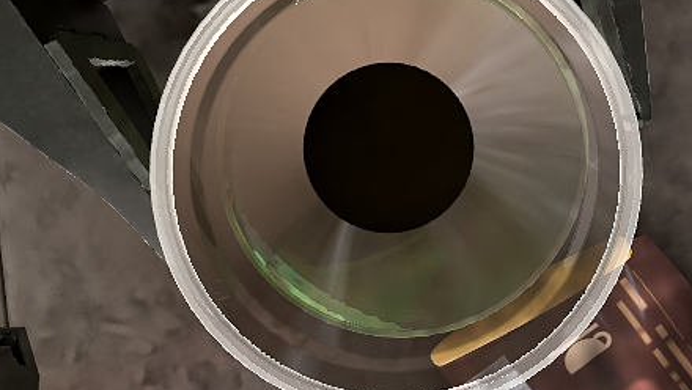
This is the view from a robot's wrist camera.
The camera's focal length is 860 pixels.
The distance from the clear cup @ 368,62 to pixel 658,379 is 11.8 cm.
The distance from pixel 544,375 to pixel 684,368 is 3.9 cm.
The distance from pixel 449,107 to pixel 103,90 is 8.3 cm.
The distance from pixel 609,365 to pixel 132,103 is 14.1 cm.
